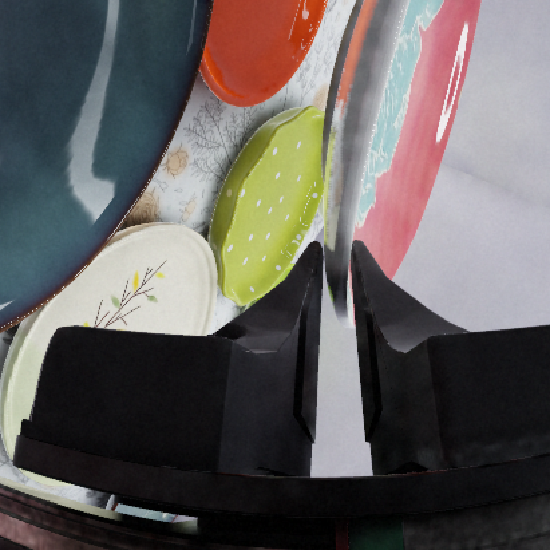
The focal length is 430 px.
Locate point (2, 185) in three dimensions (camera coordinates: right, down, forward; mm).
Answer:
(-109, -29, 144)

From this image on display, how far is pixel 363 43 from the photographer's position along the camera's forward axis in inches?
3.33

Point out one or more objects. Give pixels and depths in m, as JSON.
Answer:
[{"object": "olive green plate", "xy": [280, 159], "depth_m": 0.369}, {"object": "red plate", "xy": [388, 66], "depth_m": 0.080}]

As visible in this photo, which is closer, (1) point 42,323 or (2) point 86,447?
(2) point 86,447

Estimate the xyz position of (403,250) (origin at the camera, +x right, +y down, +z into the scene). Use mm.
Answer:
(77, -14, 249)

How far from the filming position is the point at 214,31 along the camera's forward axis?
216mm

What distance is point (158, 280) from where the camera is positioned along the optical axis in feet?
0.943

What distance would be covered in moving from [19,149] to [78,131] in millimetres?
28

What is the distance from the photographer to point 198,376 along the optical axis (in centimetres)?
3.7

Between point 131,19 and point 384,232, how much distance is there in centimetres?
16.8

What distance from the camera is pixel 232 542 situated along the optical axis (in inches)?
1.39

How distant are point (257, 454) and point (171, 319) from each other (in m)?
0.289

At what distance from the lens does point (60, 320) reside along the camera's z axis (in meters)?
0.217

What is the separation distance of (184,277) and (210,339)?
287 millimetres

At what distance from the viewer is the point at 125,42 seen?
157 millimetres

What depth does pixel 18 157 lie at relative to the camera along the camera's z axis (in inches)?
5.73

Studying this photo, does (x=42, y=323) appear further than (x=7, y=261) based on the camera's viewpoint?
Yes

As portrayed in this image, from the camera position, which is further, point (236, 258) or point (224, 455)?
point (236, 258)
